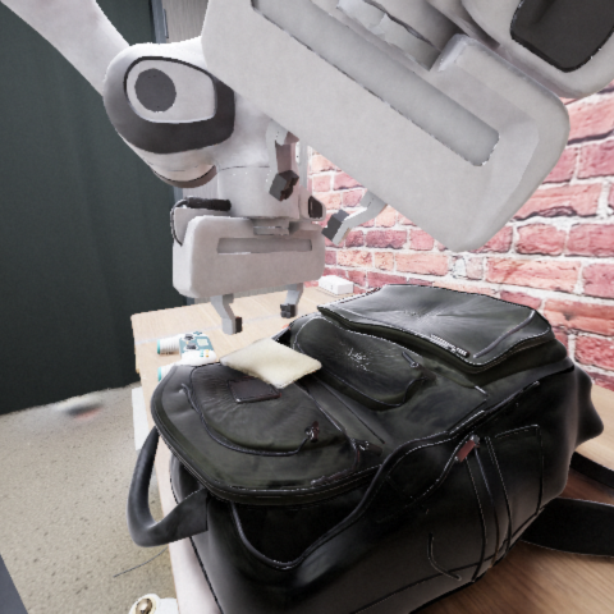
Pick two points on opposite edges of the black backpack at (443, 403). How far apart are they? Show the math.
Physical span ≈ 34.6 cm
Endpoints: (425, 285), (472, 584)
Apparent span = √((472 - 425)² + (584 - 285)²) = 303 px
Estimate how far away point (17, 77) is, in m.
1.421
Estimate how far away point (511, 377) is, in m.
0.305
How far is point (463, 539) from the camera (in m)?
0.218
